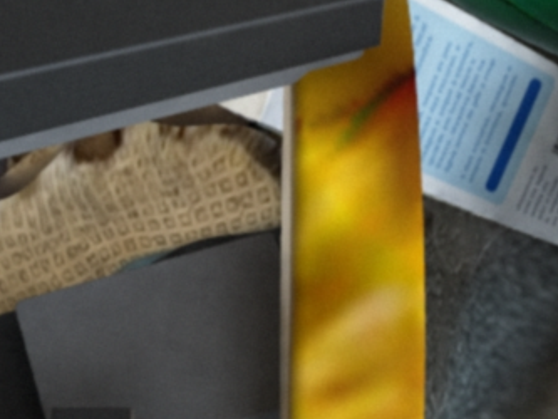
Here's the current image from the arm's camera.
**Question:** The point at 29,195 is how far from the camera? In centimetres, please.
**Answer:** 77.3 centimetres

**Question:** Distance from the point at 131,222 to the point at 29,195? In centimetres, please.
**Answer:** 7.5 centimetres

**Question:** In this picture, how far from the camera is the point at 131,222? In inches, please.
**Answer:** 28.9 inches

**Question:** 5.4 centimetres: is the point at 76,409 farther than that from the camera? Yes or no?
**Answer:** yes

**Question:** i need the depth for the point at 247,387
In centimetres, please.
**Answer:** 17.5 centimetres

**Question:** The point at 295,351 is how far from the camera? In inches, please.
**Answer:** 4.6 inches

